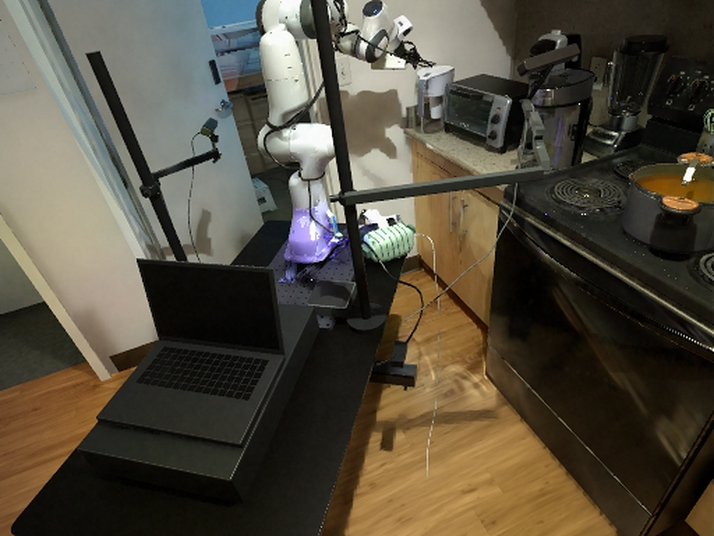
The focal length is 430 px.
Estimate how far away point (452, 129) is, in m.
1.929
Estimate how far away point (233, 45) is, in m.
3.084
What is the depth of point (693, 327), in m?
0.916
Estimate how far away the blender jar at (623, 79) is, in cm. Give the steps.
Actual span ≈ 16.0 cm
Opposite edges: (605, 75), (652, 87)
Apparent span = √((652 - 605)² + (87 - 75)²) = 49 px
Depth = focal length · actual span / apparent span = 430 · 16.0 / 49 = 140.4 cm
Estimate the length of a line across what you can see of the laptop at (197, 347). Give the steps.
Actual span ≈ 35.4 cm
Opposite edges: (181, 436), (214, 263)
Apparent span = √((214 - 181)² + (436 - 263)²) = 176 px
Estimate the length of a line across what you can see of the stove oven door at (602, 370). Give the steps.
Actual span ≈ 74.9 cm
Opposite edges: (491, 303), (705, 433)
Apparent span = √((705 - 491)² + (433 - 303)²) = 250 px
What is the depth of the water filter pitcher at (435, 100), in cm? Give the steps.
Actual span ≈ 25.0 cm
Opposite edges: (435, 75), (435, 133)
Apparent span = 133 - 75 = 58 px
Depth = focal length · actual span / apparent span = 430 · 25.0 / 58 = 185.3 cm
